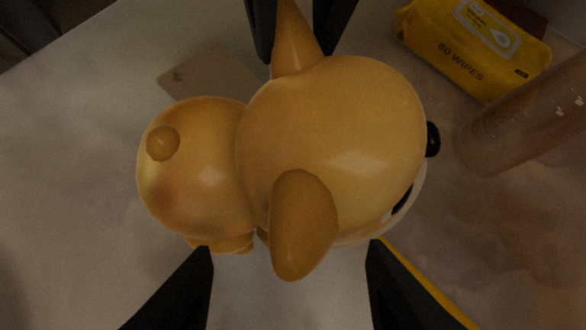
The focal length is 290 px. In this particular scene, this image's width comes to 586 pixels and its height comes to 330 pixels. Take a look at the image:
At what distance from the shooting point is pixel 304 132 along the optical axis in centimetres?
11.2

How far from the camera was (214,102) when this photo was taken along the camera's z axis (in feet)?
0.50

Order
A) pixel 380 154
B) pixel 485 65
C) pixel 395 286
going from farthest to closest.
pixel 485 65 > pixel 380 154 > pixel 395 286

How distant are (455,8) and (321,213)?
41.7 centimetres

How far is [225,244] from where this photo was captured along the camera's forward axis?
0.15 m

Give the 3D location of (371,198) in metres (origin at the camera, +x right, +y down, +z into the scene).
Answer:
(0.029, 0.013, 0.110)

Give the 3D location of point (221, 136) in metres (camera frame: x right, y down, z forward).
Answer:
(-0.035, -0.014, 0.141)

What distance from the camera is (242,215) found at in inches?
5.61

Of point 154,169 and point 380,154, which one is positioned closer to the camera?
point 380,154

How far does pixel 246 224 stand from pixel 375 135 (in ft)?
0.25

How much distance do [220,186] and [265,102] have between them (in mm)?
44

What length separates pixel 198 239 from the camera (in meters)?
0.15

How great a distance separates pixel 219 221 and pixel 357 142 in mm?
75

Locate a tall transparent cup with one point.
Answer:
(537, 113)

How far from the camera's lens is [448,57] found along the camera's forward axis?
1.310 feet

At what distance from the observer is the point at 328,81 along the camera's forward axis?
0.398 ft

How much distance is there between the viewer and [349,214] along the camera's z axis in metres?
0.11

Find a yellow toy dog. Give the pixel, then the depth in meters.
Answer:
(341, 123), 0.113 meters

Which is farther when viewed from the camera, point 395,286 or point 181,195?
point 181,195
